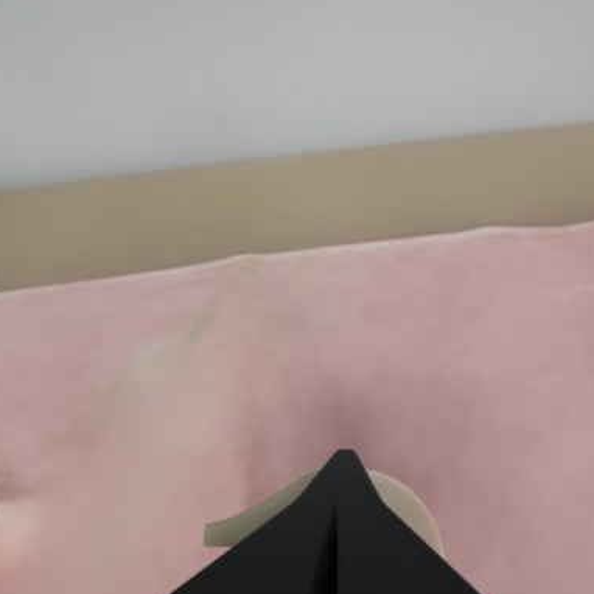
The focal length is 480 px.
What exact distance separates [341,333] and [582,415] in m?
0.18

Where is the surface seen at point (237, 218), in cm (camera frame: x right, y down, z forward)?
(-5.2, -7.2, 46.6)

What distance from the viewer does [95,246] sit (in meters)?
0.46

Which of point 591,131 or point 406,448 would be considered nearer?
point 406,448

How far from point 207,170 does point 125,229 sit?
109 millimetres

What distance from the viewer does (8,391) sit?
0.36 m

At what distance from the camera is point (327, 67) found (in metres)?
0.47

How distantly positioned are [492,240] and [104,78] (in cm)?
37.2

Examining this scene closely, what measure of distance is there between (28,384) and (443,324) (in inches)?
11.84

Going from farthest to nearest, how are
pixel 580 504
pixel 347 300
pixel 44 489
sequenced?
pixel 347 300 → pixel 44 489 → pixel 580 504

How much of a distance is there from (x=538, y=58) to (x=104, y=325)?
1.594 feet

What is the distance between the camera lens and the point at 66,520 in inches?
11.58

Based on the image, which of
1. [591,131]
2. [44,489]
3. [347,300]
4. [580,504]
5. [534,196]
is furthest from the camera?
[591,131]

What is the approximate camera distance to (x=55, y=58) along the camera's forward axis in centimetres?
44.7

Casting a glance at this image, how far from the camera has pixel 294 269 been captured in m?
0.41

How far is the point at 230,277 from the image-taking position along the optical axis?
41.2cm

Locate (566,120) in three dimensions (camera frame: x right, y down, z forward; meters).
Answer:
(0.318, -0.206, 0.531)

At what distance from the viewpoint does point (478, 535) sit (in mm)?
254

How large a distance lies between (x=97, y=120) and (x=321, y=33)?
22.4cm

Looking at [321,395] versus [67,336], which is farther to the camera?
[67,336]

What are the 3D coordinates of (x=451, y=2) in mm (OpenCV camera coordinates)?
(144, -267, 433)

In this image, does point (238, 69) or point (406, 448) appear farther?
point (238, 69)

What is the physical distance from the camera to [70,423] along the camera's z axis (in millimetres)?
337
